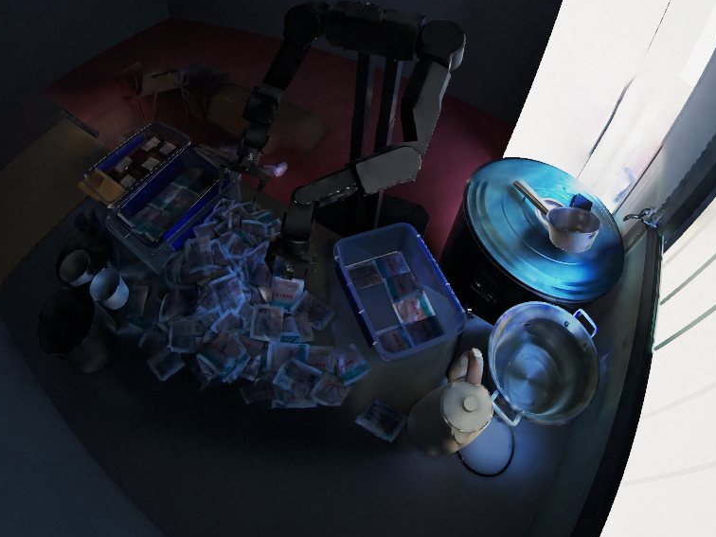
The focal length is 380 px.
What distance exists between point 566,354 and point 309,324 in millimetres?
718

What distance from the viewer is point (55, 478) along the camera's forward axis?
1.608ft

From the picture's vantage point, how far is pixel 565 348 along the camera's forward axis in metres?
0.918

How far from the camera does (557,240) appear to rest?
3.393ft

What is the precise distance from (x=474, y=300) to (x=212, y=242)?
88.3 centimetres

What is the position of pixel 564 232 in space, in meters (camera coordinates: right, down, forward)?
(0.602, -0.105, 0.986)

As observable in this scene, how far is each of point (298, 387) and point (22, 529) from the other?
27.29 inches

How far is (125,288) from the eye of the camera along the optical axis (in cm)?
97.1

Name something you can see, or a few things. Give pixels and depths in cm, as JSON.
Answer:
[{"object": "steel stockpot", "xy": [550, 384], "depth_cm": 93.8}, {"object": "clear plastic container", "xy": [380, 242], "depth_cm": 109.4}, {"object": "cream container", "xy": [466, 402], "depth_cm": 66.9}]

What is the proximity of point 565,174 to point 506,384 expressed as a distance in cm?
90.8

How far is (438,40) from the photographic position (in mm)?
845

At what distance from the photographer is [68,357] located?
2.479ft

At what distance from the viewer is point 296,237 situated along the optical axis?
896mm

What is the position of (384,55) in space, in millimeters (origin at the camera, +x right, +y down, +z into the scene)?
(75, -589, 931)

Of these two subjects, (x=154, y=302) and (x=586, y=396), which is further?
(x=154, y=302)

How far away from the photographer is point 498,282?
112.7 centimetres

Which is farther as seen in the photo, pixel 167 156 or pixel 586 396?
pixel 167 156

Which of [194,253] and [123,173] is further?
[123,173]
